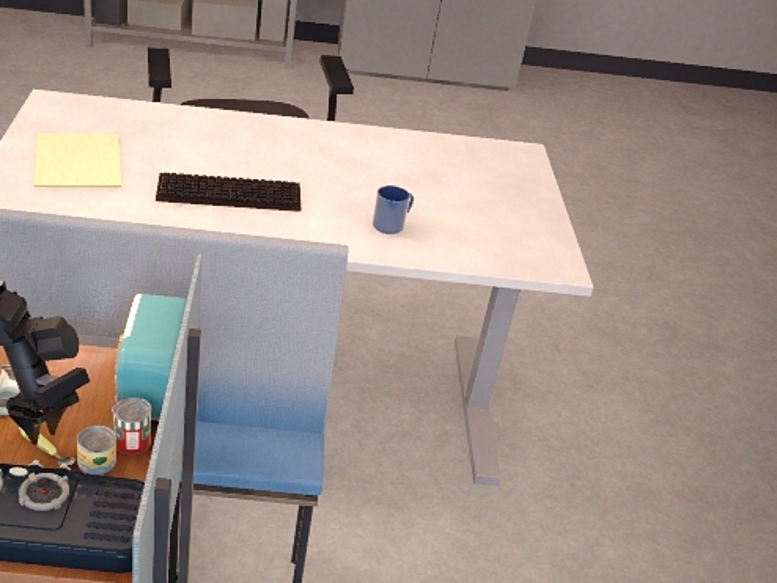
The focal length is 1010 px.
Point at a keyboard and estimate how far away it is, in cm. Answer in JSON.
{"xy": [263, 190], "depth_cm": 253.6}
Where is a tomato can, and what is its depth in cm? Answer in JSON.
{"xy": [131, 409], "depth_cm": 179.5}
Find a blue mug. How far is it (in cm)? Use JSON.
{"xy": [397, 197], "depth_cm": 247.9}
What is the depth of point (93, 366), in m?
2.00
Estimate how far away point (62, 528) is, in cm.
160.1
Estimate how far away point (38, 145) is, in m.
2.64
